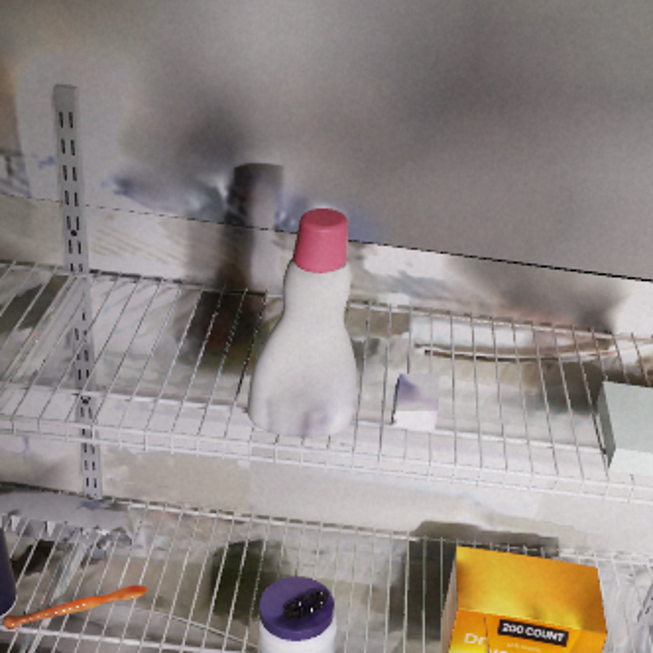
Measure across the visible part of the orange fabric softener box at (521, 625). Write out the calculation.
Actual span ≈ 20.7 cm
Endpoints: (442, 613), (605, 639)
Span in the image = √((605 - 442)² + (639 - 613)²) = 165 px
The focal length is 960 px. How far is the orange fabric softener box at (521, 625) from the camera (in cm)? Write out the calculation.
Distance from the camera = focal length × actual span / span in the image = 960 × 20.7 / 165 = 120.4 cm
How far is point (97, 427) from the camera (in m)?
0.925
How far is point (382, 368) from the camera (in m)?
1.257
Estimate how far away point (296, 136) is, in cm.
108.1
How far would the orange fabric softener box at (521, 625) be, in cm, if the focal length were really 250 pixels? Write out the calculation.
Distance from the camera = focal length × actual span / span in the image = 250 × 20.7 / 165 = 31.4 cm
